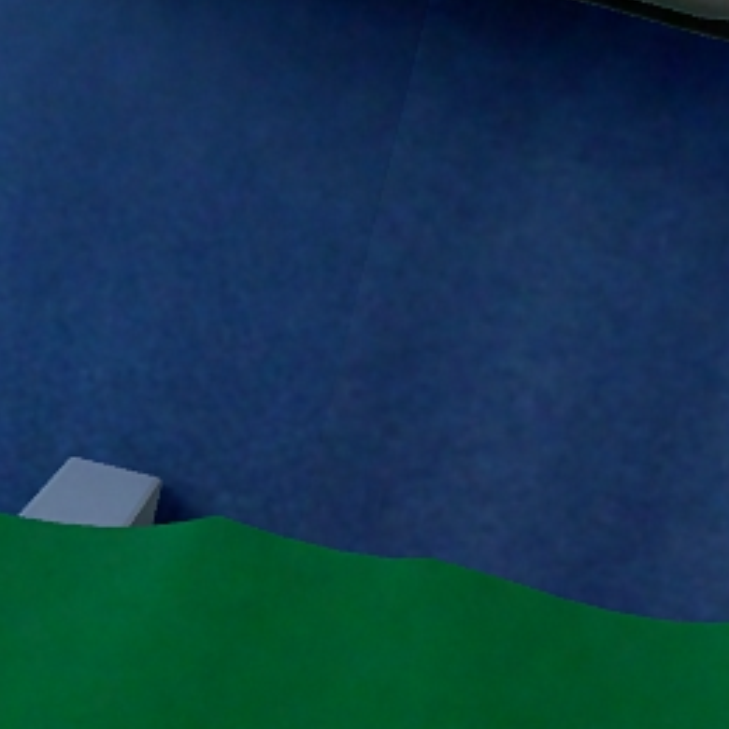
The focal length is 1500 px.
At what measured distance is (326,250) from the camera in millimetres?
912

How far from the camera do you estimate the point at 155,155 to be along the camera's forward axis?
0.91 m

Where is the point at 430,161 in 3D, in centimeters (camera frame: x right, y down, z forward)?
(4.0, -12.2, 89.4)

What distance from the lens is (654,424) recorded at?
0.92 m

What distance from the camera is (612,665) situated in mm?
387

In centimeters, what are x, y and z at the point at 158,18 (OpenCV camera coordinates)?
(-12.1, -20.5, 88.7)

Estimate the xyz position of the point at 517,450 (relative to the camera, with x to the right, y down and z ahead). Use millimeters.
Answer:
(96, 53, 933)

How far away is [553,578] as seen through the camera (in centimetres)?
95.2

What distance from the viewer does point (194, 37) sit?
0.89 meters

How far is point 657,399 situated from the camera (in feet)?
3.01

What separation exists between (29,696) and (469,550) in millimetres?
647

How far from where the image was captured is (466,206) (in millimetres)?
899

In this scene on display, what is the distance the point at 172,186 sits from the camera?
0.91 metres
